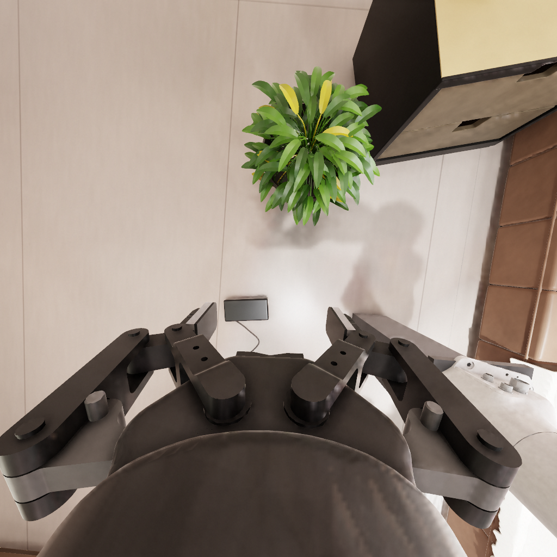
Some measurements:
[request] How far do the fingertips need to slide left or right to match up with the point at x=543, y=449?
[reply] 344 millimeters right
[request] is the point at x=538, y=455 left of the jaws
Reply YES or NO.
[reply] NO
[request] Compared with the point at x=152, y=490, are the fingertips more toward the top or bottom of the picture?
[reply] Top
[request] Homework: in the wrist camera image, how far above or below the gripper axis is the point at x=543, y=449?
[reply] 208 millimeters down
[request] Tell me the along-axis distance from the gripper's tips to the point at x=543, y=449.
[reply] 36 millimeters
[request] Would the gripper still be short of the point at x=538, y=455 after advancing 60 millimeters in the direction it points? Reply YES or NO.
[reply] NO
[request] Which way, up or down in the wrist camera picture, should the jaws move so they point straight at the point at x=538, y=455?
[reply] Down
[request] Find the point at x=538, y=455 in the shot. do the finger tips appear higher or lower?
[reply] Higher
